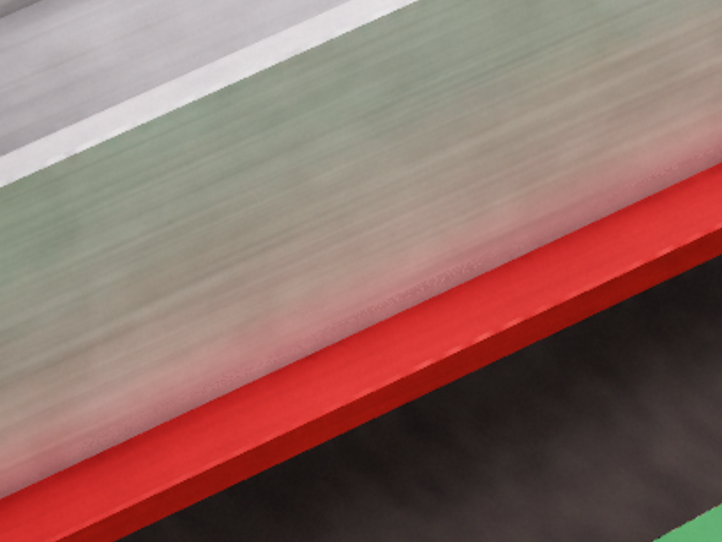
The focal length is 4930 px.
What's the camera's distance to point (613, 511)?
Around 0.523 m
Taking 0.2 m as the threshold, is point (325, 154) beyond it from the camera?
Yes
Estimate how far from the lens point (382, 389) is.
Around 0.421 m
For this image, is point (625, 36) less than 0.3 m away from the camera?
No
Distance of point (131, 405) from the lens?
Around 0.416 m
